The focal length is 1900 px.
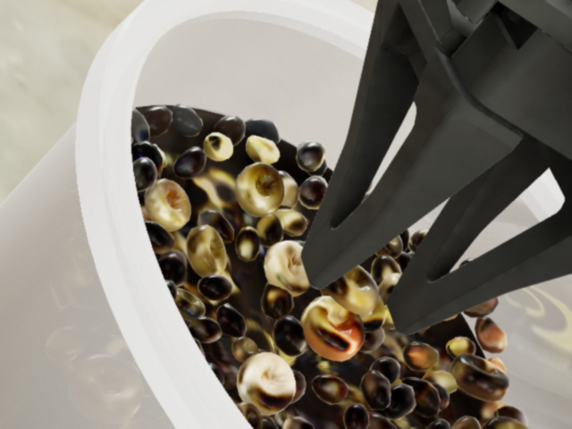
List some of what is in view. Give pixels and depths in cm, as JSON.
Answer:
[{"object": "olive slice", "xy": [328, 316], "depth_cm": 49.8}]

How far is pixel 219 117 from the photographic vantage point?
1.781 feet

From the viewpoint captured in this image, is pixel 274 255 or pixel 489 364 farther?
pixel 489 364

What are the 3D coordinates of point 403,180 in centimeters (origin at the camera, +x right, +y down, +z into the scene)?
(2.8, -0.8, 44.9)

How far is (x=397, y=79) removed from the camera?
0.480m

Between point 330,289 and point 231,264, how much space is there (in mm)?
33

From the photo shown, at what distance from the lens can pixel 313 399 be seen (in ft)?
1.670

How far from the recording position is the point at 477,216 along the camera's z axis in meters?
0.501

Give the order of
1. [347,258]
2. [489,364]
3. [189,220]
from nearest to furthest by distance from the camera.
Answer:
[347,258] → [189,220] → [489,364]

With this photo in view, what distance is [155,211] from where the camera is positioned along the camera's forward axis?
49.7cm

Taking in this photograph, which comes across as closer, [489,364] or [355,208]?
[355,208]

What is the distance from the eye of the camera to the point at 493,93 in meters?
0.427

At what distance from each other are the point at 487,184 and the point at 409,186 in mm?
56

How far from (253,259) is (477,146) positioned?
10.0 cm

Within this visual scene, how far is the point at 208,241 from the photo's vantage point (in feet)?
1.647

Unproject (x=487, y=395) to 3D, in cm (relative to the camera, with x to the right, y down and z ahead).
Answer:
(5.7, 5.1, 53.7)

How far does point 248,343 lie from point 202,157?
6.1 cm

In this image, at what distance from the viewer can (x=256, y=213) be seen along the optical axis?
51.8 cm
